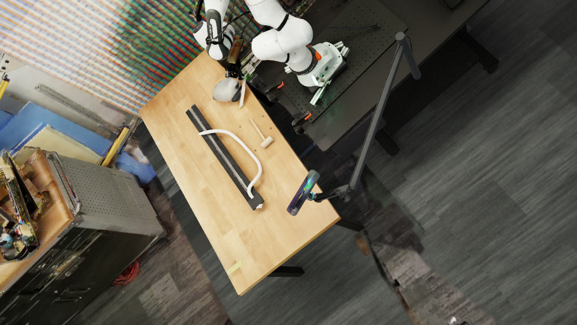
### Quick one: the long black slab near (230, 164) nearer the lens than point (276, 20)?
No

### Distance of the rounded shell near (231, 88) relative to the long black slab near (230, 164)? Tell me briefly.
Just about 1.2 ft.

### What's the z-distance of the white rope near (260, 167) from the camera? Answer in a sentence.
I'd say 7.5 ft.

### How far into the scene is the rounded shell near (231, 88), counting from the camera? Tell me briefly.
Close to 7.7 ft.

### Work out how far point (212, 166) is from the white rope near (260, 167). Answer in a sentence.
That's roughly 0.9 ft.

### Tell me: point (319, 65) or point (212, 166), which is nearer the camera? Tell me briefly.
Going with point (319, 65).

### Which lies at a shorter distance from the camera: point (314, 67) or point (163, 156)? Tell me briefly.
Point (314, 67), by the look of it.

